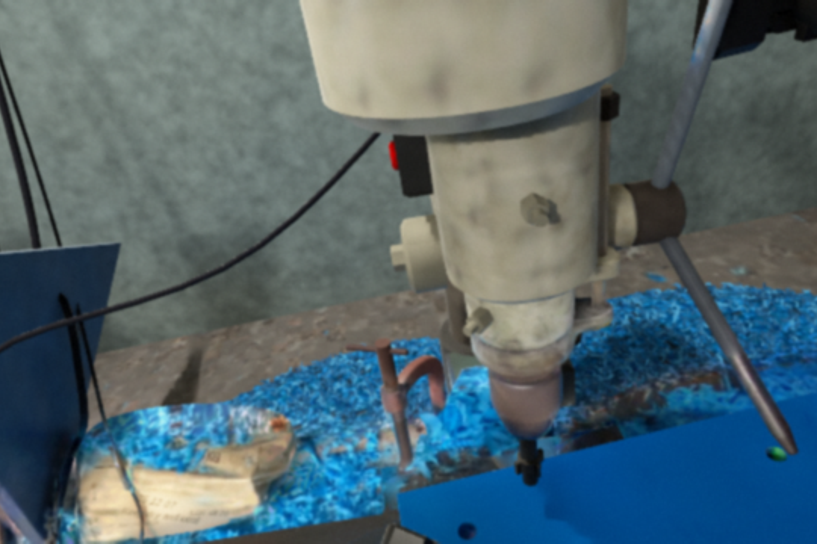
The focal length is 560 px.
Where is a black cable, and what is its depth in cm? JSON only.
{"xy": [15, 153], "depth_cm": 119.4}
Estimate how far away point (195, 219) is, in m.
1.714
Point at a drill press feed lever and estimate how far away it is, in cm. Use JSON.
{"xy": [667, 216], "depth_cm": 43.1}
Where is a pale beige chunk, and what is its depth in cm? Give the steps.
Location: (209, 473)
Edge pixels: (128, 480), (296, 438)
Apparent span = √((296 - 128)² + (480 - 438)²) = 173 px
True span ≈ 36.5 cm
Depth = focal length · true span / apparent span = 560 · 36.5 / 173 = 118.2 cm
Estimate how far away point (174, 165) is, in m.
1.624
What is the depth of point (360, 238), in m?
1.827
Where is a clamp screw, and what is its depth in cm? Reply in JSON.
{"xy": [392, 404], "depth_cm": 62.1}
